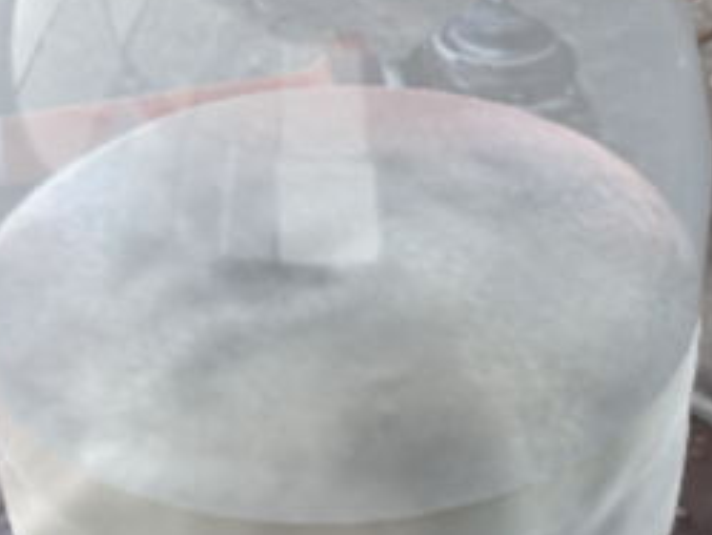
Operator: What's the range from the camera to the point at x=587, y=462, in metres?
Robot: 0.151 m from the camera.
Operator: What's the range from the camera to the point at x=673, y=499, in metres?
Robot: 0.173 m from the camera.
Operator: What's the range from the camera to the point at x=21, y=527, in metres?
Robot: 0.168 m from the camera.
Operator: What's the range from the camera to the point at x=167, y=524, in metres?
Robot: 0.148 m from the camera.
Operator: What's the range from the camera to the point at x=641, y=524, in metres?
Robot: 0.165 m from the camera.
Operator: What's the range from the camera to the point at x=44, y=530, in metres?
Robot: 0.164 m from the camera.
